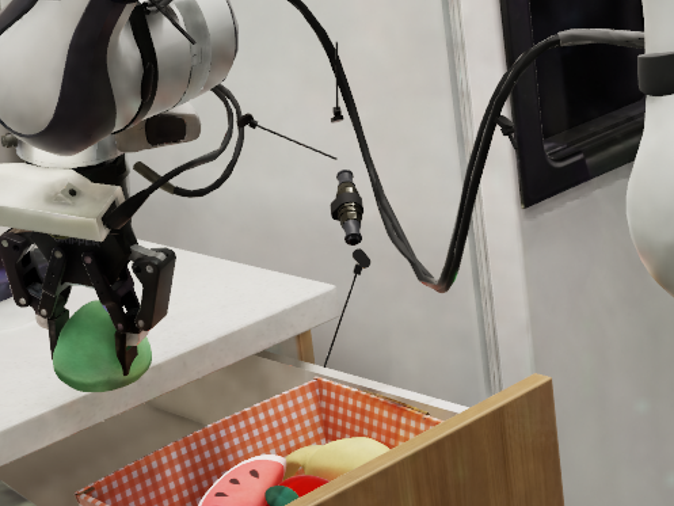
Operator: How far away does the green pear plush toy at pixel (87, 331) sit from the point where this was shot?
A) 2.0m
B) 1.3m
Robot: B
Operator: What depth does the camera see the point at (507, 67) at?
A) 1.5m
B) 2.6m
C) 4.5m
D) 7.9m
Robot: A
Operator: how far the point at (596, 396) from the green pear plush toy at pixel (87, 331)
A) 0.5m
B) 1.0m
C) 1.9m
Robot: A
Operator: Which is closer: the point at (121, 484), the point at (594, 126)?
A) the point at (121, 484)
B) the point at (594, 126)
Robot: A
